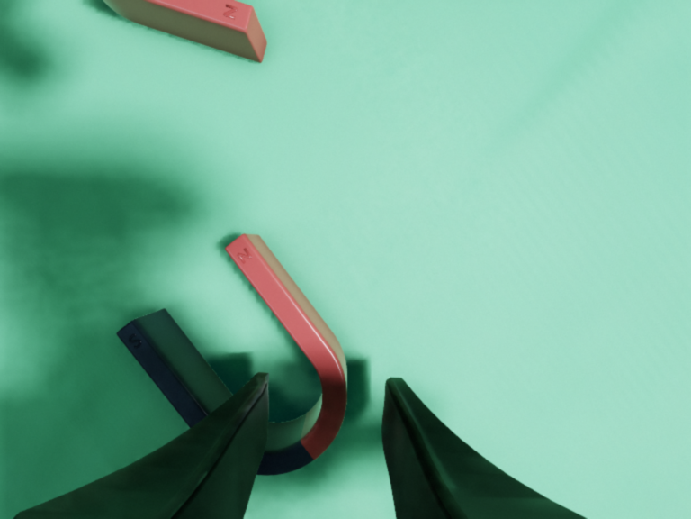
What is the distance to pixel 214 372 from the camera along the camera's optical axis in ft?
0.437

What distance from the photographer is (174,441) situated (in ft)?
0.229

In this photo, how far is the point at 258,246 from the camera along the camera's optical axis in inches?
4.63

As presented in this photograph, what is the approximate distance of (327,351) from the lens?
0.113 metres

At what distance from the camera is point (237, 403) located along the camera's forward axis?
0.287 ft

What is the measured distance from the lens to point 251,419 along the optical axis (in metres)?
0.087

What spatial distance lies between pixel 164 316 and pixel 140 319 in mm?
12

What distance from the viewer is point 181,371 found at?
11.7cm

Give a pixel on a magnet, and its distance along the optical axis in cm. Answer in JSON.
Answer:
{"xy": [321, 422], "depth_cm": 11.4}

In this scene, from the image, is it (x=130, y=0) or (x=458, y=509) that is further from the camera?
(x=130, y=0)

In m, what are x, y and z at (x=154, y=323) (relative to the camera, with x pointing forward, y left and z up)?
(0.121, 0.072, -0.024)

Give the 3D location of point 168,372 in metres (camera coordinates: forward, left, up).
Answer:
(0.114, 0.063, -0.040)

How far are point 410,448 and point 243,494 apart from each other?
4.7 centimetres

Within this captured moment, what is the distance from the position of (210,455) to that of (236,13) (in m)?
0.129

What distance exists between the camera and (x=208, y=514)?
0.061 metres

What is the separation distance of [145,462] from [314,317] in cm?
6.7

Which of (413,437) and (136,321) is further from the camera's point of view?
(136,321)

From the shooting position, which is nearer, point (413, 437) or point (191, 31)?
point (413, 437)
